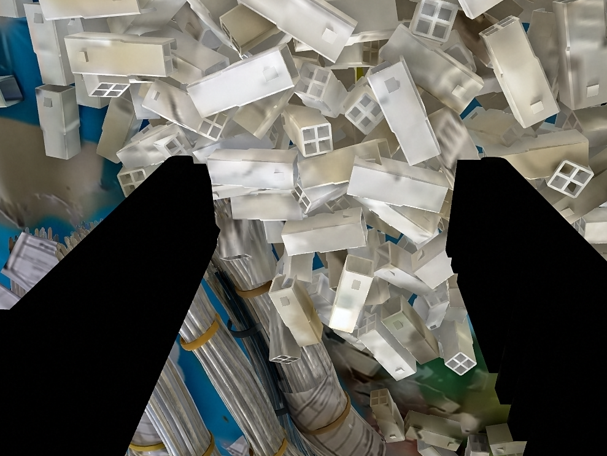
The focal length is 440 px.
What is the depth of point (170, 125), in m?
0.142
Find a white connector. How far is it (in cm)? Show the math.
Position in the image: (413, 115)
Endpoints: (383, 62), (424, 160)
Span in the image = sqrt((424 - 383)**2 + (160 - 62)**2) = 106 px
True span ~ 2.7 cm
Depth = focal length * true span / span in the image = 440 * 2.7 / 106 = 11.2 cm
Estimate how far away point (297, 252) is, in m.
0.144
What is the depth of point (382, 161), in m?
0.123
